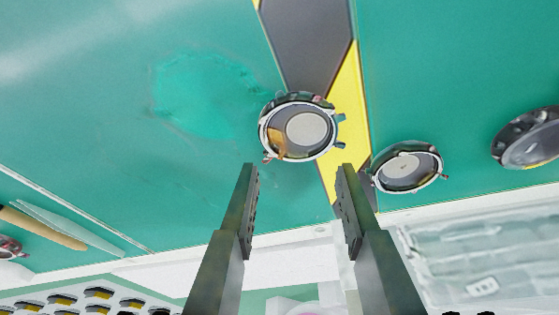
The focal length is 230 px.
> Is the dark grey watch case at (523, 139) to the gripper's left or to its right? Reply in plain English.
Confirmed: right.
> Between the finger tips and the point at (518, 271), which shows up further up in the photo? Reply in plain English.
The finger tips are further up in the photo.
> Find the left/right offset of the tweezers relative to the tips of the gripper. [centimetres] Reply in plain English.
I'd say 21.2 cm to the left.
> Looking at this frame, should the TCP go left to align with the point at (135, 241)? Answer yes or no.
yes
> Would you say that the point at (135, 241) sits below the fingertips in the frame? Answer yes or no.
Yes.
